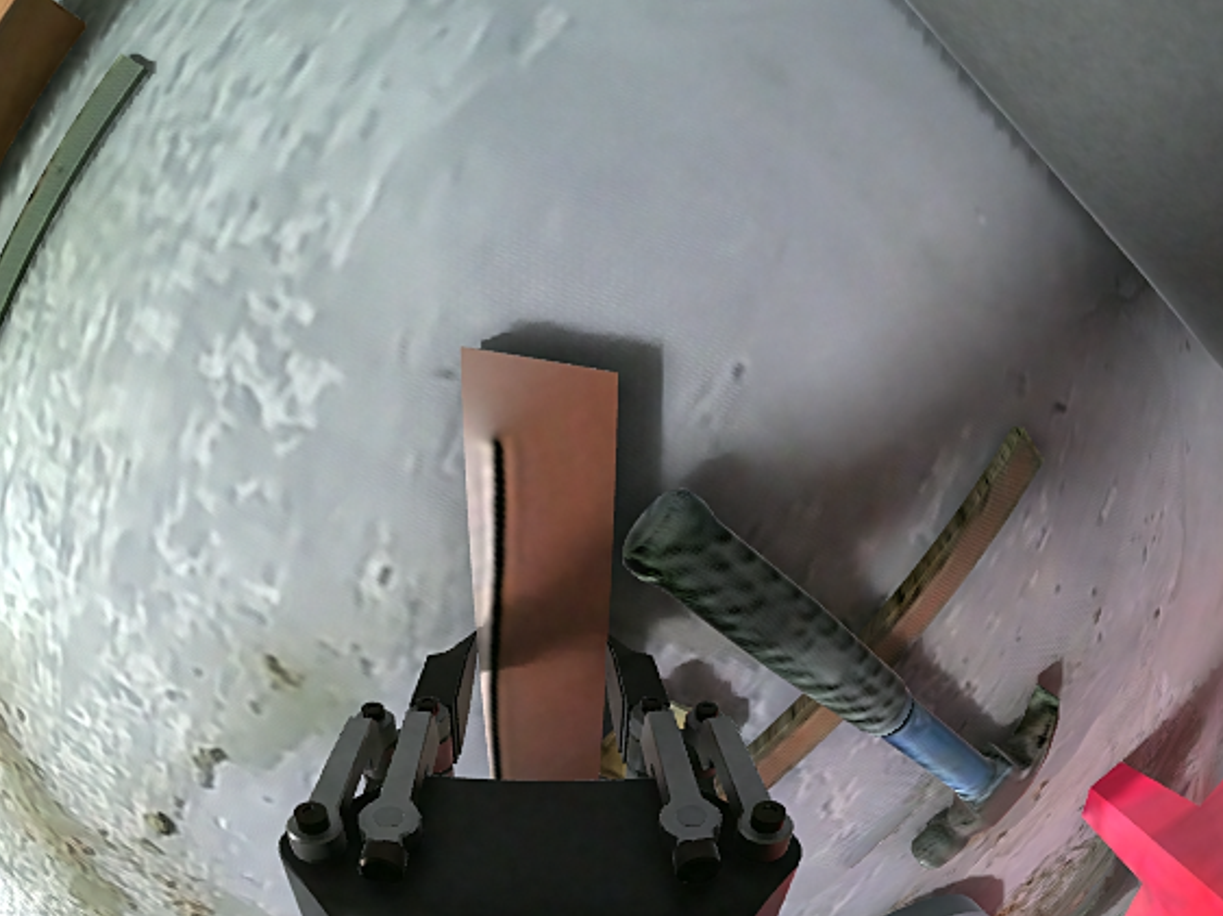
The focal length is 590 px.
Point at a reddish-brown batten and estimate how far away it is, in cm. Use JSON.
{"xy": [549, 505], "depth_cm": 17.3}
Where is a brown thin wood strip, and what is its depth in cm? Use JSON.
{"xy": [912, 621], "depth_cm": 19.1}
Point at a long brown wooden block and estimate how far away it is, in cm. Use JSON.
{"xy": [16, 20], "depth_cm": 14.0}
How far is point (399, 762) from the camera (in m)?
0.098
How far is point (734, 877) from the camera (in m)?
0.072
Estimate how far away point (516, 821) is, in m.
0.089
